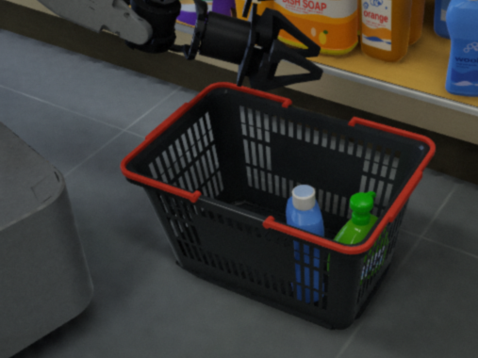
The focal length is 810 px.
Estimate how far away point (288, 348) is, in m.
1.070
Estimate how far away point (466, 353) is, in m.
1.053
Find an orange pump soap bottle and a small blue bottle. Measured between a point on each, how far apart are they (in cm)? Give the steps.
Orange pump soap bottle: at (374, 1), depth ≈ 128.3 cm
Small blue bottle: at (467, 31), depth ≈ 117.8 cm
Offset in the image plane ≈ 14.0 cm
Depth offset = 128.3 - 117.8 = 10.5 cm
Distance = √(offset in the image plane² + depth offset²) = √(14.0² + 10.5²) = 17.5 cm
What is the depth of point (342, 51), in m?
1.349
